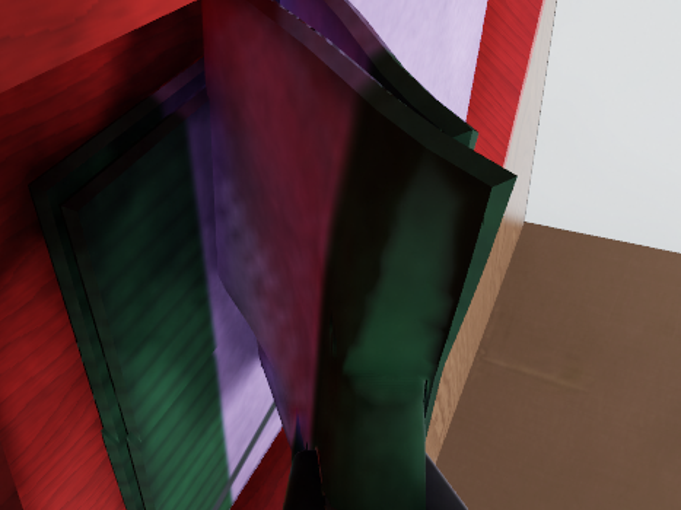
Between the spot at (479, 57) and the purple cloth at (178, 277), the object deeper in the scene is the spot at (479, 57).
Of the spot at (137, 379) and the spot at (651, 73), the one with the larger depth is the spot at (651, 73).
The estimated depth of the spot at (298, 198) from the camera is 10.8 centimeters.
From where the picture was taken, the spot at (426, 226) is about 7.9 centimeters away.
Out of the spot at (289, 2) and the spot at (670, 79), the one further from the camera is the spot at (670, 79).
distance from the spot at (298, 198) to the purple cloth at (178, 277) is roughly 4.9 centimeters
